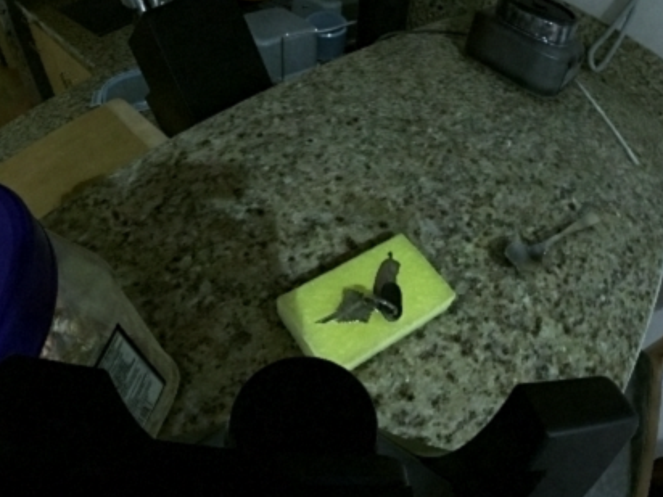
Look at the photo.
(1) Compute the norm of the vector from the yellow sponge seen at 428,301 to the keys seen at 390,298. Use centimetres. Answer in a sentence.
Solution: Between the yellow sponge seen at 428,301 and the keys seen at 390,298, the distance is 3.1 cm.
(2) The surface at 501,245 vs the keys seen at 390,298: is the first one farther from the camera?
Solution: Yes.
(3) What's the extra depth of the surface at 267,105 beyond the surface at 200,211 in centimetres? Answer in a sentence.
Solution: Along the viewing axis, the surface at 267,105 lies beyond the surface at 200,211 by 10.1 cm.
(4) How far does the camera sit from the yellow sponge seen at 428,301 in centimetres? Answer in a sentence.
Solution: Measured from the camera, the yellow sponge seen at 428,301 is 29.5 cm away.
